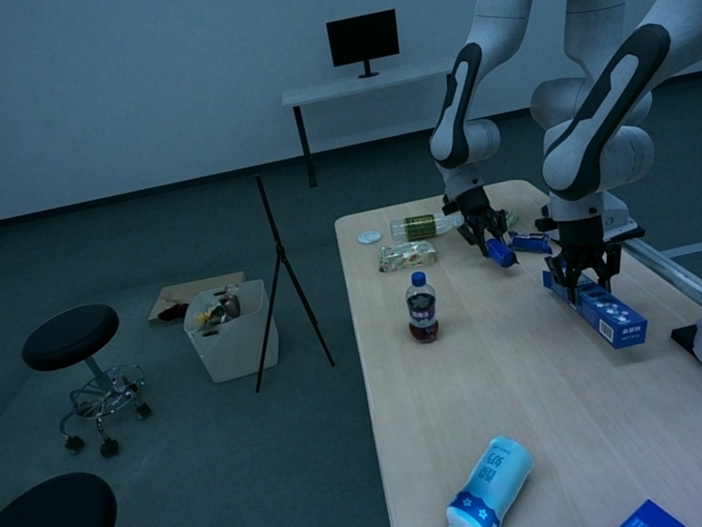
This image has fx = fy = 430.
Query: Hey, which is nearer the camera, the clear water bottle at pixel (407, 225) or the surface at (536, 439)? Tell me briefly.
Result: Looks like the surface at (536, 439).
Query: Which has more distance from the camera: the dark drink bottle at pixel (425, 297) or the light blue bottle at pixel (495, 498)? Answer in a sentence.
Result: I'd go with the dark drink bottle.
Query: Let me know the depth of the stool at pixel (45, 352). Answer in a sentence.
Result: The depth is 1.430 m.
Query: Give me the depth of the surface at (465, 247). Answer in a sentence.
Result: The depth is 1.205 m.
Query: Compute the depth of the surface at (92, 370) in camera coordinates. Tell me briefly.
Result: Roughly 1.633 m.
